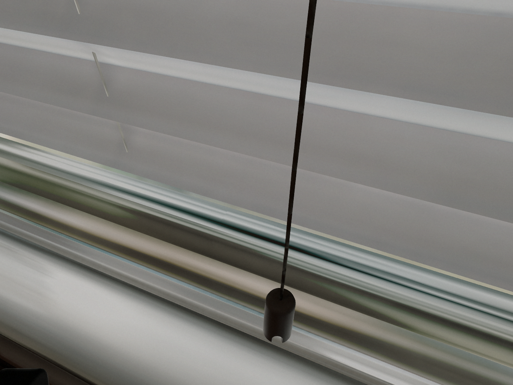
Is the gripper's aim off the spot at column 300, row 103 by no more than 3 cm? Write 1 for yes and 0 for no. 0
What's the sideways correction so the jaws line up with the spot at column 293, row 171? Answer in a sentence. I need to move sideways to line up with the spot at column 293, row 171, and the move is 0.4 cm right.
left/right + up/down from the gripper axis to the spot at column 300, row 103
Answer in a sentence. To line the gripper up with the spot at column 300, row 103 in its own frame, it should move 0.4 cm right and 5.8 cm up.
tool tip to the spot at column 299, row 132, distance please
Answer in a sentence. The separation between the fingertips and the spot at column 299, row 132 measures 5.3 cm.
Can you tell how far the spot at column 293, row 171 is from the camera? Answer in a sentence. From the lens, the spot at column 293, row 171 is about 8.1 cm away.
